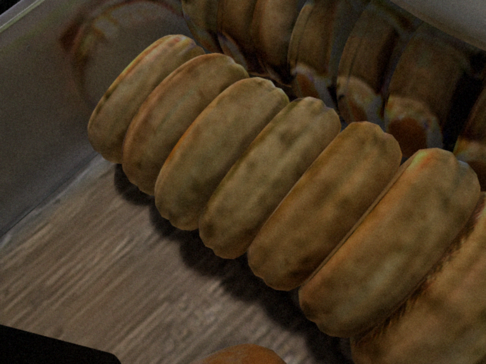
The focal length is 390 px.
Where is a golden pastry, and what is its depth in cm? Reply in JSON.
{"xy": [304, 211], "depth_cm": 15.0}
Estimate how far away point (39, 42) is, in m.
0.240
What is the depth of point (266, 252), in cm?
16.2
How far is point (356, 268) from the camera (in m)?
0.135
